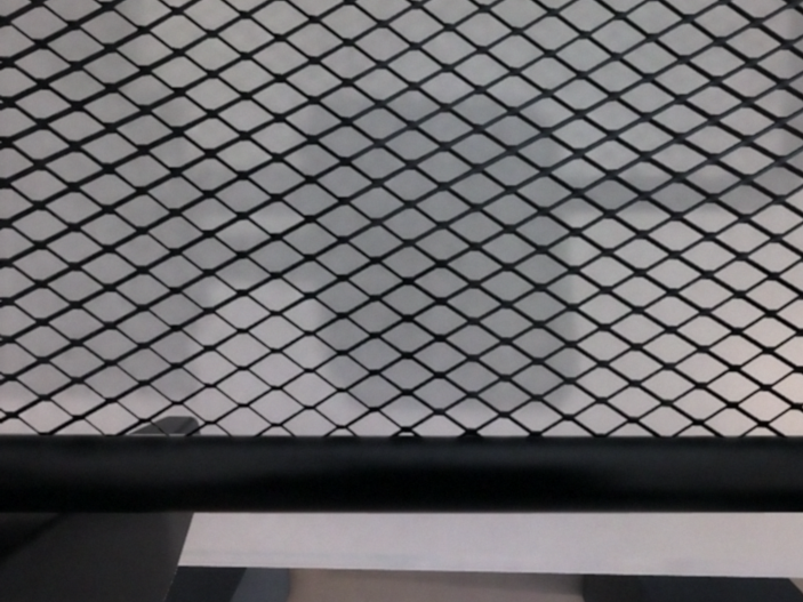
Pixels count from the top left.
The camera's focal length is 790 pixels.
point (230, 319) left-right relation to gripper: Left
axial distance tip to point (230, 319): 6.7 centimetres
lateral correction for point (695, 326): Right
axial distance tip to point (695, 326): 6.9 centimetres
